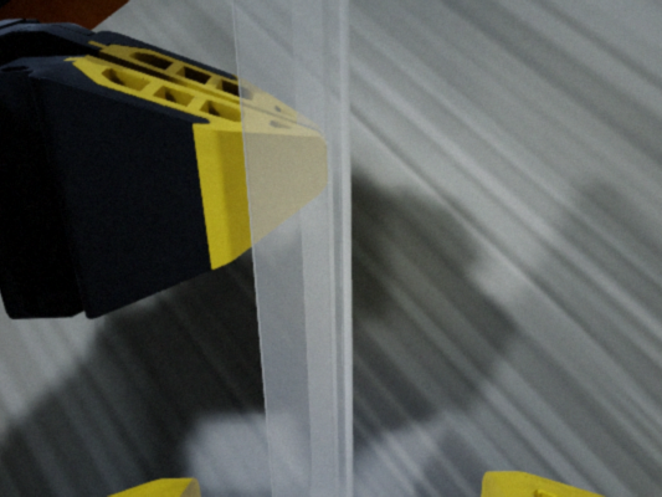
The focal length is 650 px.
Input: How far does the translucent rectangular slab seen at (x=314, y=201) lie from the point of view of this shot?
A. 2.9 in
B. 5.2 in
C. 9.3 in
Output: A
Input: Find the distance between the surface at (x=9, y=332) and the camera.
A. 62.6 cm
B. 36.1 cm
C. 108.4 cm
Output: B
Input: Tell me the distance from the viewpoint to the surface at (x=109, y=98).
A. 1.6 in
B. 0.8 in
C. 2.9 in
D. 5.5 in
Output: D
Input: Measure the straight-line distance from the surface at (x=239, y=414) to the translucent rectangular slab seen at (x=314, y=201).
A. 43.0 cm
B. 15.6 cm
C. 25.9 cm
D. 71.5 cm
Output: C
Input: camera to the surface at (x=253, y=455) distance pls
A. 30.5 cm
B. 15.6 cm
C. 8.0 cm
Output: A
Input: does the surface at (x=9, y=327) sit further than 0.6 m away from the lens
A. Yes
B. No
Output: B
